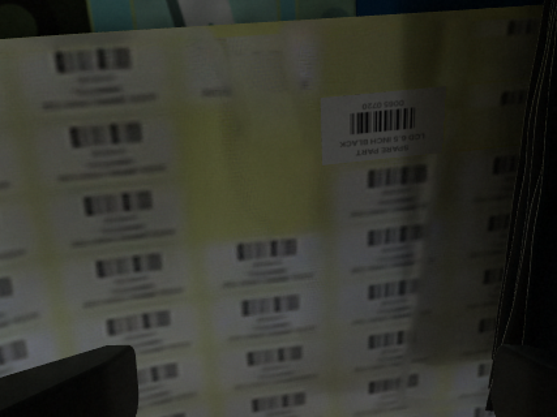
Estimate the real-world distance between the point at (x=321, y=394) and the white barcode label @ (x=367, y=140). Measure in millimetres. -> 98
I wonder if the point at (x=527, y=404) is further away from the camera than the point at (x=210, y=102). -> no
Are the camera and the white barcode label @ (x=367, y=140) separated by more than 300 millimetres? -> no
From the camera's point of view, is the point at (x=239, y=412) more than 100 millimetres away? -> yes
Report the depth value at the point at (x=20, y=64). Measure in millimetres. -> 173
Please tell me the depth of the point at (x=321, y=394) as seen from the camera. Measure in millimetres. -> 238
